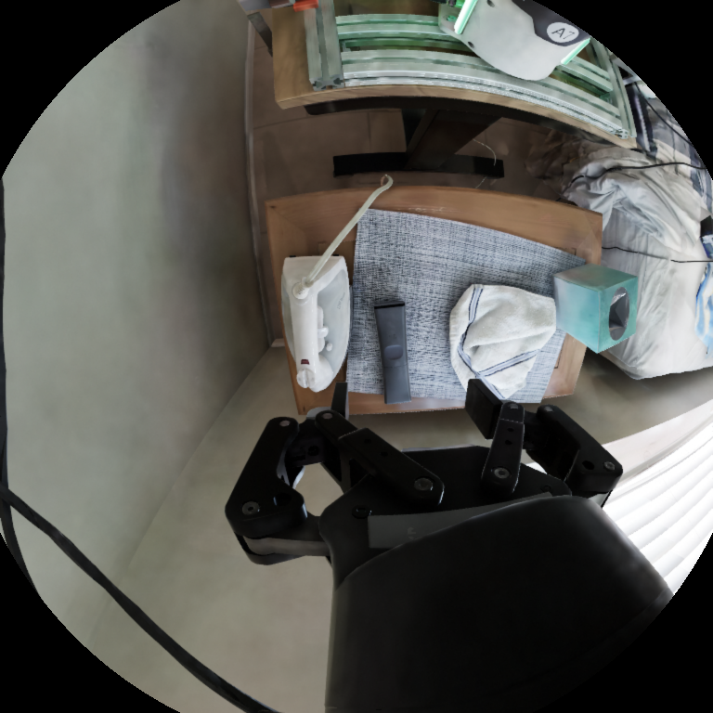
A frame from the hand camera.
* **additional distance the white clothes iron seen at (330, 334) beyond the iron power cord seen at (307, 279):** 15cm
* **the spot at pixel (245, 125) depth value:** 71cm
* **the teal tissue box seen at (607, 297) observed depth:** 28cm
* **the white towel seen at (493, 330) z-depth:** 43cm
